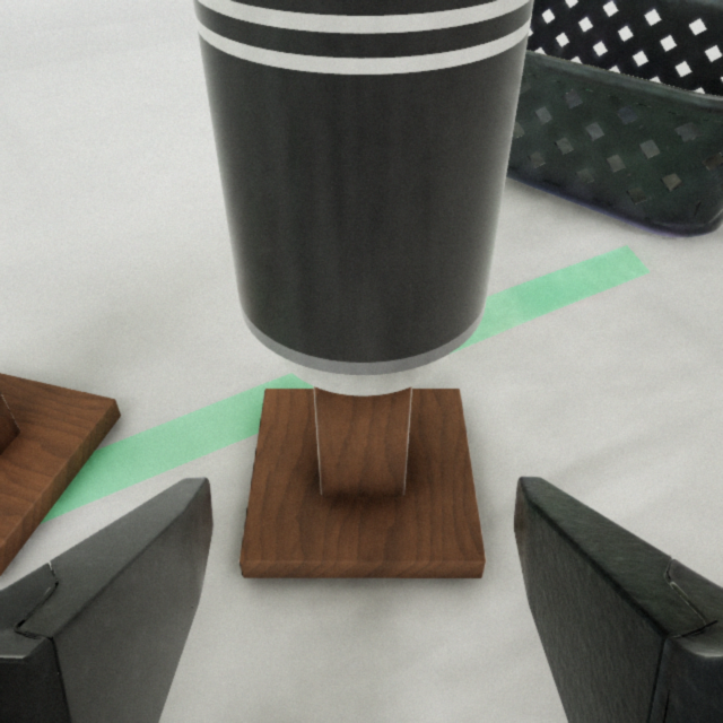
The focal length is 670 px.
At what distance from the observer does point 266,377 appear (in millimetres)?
220

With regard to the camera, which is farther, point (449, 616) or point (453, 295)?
point (449, 616)

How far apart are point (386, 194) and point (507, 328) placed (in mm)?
148

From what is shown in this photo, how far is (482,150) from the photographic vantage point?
0.334ft

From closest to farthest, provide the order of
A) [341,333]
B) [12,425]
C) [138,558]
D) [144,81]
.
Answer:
[138,558] → [341,333] → [12,425] → [144,81]

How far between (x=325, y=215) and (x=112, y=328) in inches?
6.33

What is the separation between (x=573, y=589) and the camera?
9.1 cm

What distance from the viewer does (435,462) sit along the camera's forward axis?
0.602ft

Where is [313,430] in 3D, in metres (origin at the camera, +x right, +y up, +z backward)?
(-0.014, -0.020, -0.192)

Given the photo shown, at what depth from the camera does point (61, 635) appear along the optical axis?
0.07m

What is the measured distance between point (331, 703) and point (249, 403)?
0.09m

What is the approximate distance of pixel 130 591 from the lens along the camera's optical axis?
85mm

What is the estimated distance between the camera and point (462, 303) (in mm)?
122

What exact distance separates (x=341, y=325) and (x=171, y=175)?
0.24m

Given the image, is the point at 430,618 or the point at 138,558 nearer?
the point at 138,558

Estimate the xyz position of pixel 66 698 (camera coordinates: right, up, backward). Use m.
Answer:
(-0.032, -0.036, -0.072)

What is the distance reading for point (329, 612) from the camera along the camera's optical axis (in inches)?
6.32

